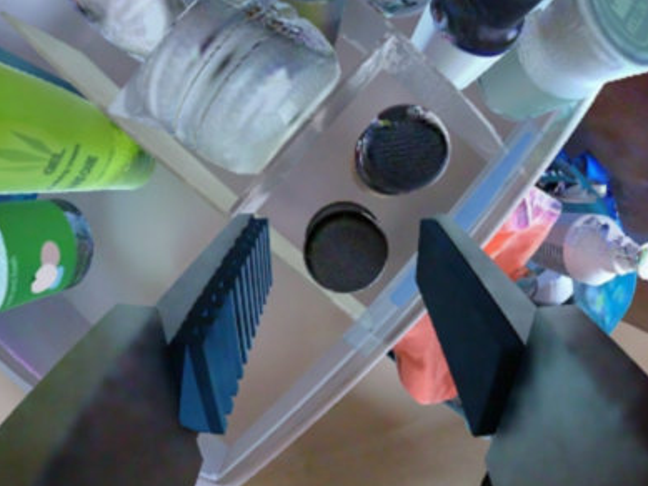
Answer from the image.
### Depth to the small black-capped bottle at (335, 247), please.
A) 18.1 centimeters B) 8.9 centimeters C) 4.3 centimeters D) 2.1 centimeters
B) 8.9 centimeters

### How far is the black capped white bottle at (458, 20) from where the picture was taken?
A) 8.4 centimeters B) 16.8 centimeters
A) 8.4 centimeters

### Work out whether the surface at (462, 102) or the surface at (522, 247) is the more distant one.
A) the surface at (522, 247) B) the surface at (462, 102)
A) the surface at (522, 247)

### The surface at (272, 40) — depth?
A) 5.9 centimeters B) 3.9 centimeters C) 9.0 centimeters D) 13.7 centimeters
C) 9.0 centimeters

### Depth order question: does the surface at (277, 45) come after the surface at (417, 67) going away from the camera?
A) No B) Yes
A) No

